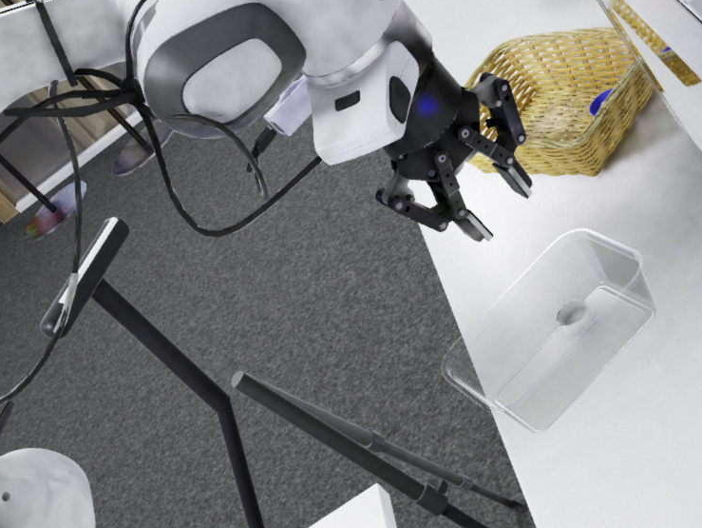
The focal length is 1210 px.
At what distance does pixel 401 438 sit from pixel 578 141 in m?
1.56

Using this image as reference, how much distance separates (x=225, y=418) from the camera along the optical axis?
5.104 feet

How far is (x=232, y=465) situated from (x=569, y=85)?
67.3 cm

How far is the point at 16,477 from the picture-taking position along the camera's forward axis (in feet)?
3.19

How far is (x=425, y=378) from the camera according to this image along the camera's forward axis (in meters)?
2.67

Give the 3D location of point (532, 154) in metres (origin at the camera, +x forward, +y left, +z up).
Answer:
(1.166, -0.175, 0.106)

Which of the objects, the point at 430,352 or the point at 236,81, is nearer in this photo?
the point at 236,81

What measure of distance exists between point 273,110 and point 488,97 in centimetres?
16.7

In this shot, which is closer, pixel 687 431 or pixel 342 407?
pixel 687 431

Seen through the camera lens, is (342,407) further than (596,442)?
Yes

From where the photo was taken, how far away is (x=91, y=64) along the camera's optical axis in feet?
2.95

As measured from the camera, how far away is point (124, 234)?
1.46 metres

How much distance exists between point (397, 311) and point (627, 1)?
7.010 ft

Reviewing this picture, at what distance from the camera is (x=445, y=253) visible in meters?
1.23

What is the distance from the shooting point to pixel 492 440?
239.6 centimetres

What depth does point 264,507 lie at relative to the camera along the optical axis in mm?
2716

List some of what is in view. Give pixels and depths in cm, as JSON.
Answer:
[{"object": "white cap", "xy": [572, 311], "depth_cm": 103.3}, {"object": "wicker basket", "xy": [541, 153], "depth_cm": 115.7}, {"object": "clear plastic container", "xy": [513, 334], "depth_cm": 102.9}]

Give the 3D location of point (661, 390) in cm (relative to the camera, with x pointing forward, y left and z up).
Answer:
(91.2, -23.5, -9.6)
